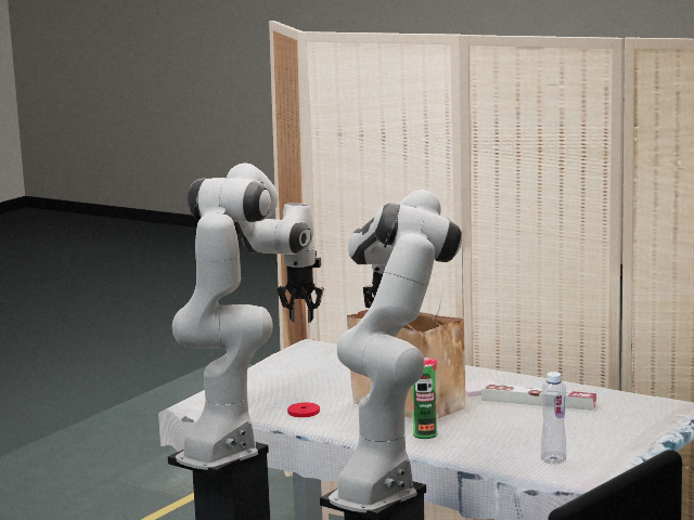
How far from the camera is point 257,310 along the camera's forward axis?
12.657ft

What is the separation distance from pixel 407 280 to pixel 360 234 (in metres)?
0.475

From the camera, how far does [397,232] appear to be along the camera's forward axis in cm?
362.5

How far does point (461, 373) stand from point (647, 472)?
3.807 feet

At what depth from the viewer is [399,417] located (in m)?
3.591

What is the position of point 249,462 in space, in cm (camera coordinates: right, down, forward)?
(-25.2, 52.6, 393.7)

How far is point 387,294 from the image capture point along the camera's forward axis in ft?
11.668

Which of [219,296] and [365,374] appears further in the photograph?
[219,296]

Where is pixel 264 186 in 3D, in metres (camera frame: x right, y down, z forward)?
(-0.210, -0.185, 3.825)

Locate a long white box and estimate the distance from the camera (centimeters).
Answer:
(524, 394), 424.7 centimeters

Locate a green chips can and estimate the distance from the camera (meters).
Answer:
(421, 398), 3.985 meters

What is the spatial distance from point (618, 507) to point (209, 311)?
4.116 ft

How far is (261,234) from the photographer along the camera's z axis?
13.769ft

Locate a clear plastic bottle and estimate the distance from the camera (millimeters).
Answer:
[555,392], 3766 millimeters

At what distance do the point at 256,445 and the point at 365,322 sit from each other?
582 mm

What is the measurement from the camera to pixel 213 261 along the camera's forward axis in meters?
3.779

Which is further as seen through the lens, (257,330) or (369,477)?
(257,330)

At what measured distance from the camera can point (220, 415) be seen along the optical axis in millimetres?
3885

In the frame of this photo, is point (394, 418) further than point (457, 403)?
No

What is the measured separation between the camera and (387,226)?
3.631m
